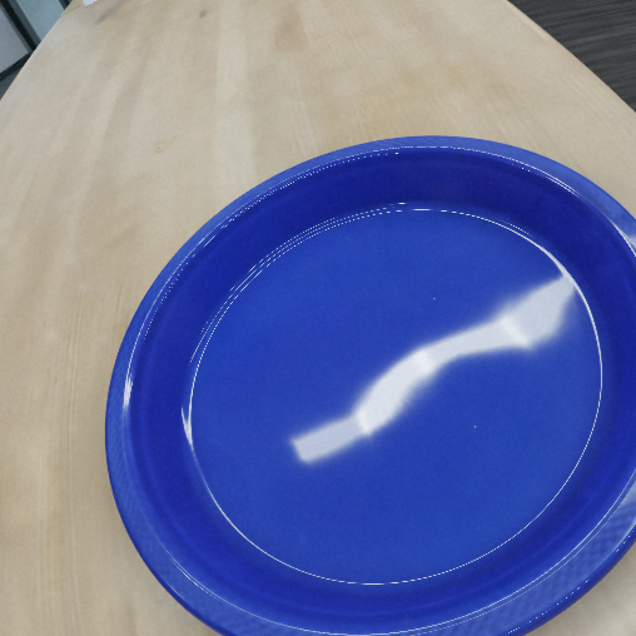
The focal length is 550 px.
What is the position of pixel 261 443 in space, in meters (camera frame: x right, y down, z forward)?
(-0.022, 0.047, 0.206)

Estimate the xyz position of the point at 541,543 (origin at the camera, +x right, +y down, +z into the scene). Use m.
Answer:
(0.061, 0.064, 0.138)

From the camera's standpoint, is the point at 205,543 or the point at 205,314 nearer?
the point at 205,543

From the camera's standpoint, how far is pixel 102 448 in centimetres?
23.5

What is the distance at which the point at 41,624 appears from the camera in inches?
7.61

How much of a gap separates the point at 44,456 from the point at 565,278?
9.84 inches

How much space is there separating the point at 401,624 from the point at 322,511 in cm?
5.7

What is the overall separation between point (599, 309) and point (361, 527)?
11.7cm

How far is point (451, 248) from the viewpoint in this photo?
23.0cm

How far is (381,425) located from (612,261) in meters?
0.10

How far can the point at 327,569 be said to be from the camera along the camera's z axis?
17.0cm

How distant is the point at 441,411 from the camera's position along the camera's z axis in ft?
0.62

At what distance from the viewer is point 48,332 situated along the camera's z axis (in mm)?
298

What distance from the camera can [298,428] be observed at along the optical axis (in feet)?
0.67

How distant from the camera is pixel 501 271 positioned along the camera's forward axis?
0.21 meters

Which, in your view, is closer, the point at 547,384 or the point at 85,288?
the point at 547,384

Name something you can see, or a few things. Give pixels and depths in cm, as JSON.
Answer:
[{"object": "blue plate", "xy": [377, 440], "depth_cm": 19.1}]

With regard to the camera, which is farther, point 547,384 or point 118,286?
point 118,286
